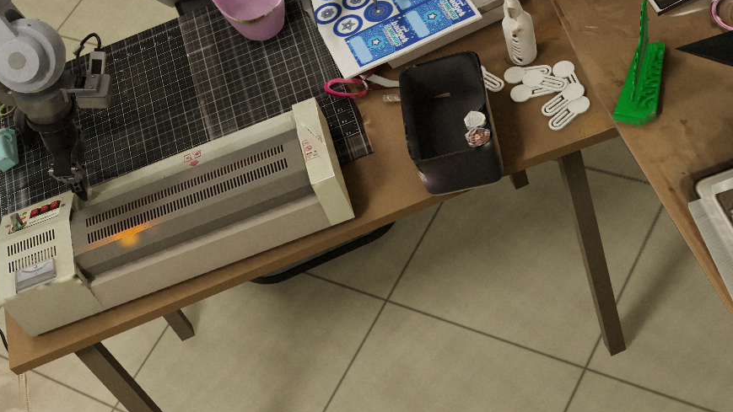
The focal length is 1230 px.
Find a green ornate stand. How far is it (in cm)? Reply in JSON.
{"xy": [644, 78], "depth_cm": 166.7}
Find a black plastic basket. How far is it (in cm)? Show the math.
Location: (444, 138)
Edge pixels: (433, 59), (463, 190)
Apparent span = √((463 − 433)² + (190 − 59)²) = 134 px
Real span ≈ 19.7 cm
Depth = focal length × real span ÷ apparent span = 1230 × 19.7 ÷ 134 = 180.8 cm
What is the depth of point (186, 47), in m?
2.041
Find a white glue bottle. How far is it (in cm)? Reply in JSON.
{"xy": [525, 55], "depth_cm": 177.2}
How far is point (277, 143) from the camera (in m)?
1.708
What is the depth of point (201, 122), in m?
1.926
